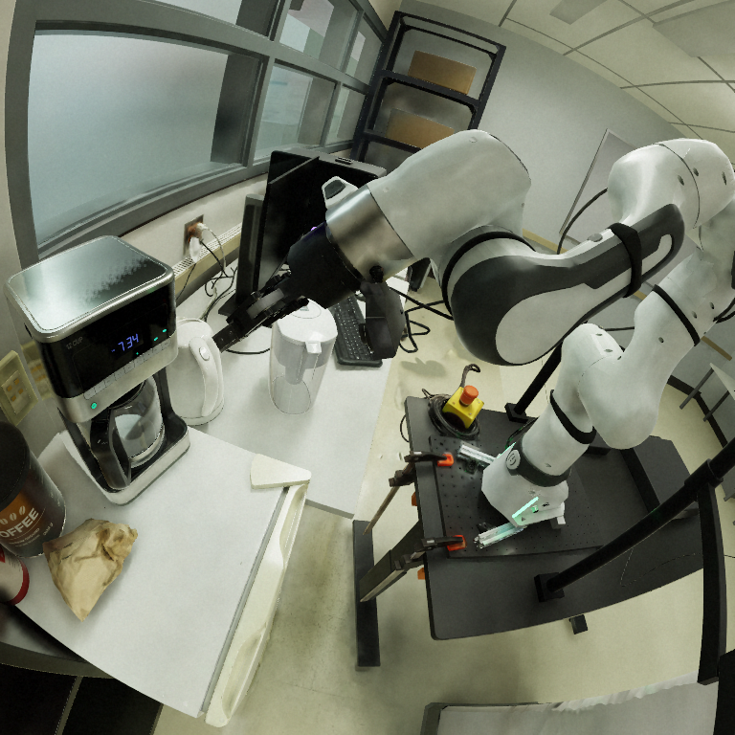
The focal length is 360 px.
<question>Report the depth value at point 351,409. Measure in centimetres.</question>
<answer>100.0</answer>
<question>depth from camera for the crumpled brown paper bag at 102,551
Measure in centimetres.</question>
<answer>38.3</answer>
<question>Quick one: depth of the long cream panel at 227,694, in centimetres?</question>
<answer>34.5</answer>
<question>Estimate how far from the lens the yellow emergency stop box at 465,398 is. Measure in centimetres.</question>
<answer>85.8</answer>
